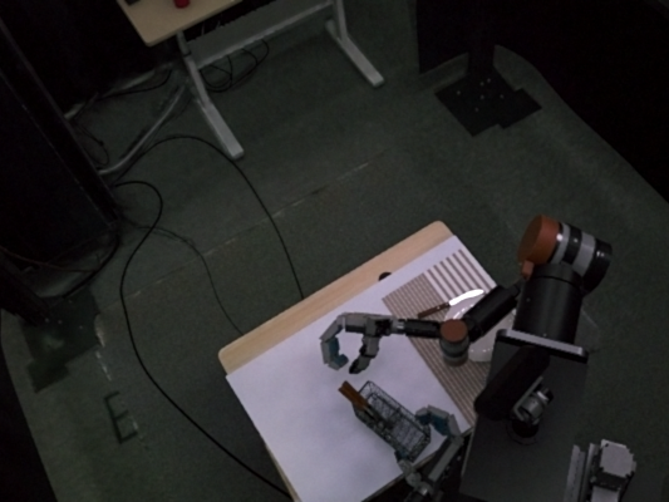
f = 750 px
1. I want the depth gap: how far behind the black wire utensil holder at (382, 432) is the striped placemat at (427, 285)? Use cm.
~29 cm
2. How far does the camera sit from the point at (520, 331)? Use cm.
~156 cm
3. What is the depth value of the point at (203, 344)? Use cm.
~298 cm
4. Where along the depth axis is the point at (319, 215), counting from the camera? Use cm.
~322 cm
5. From where this photo was taken, how far away is the point at (142, 225)? Use cm.
~330 cm
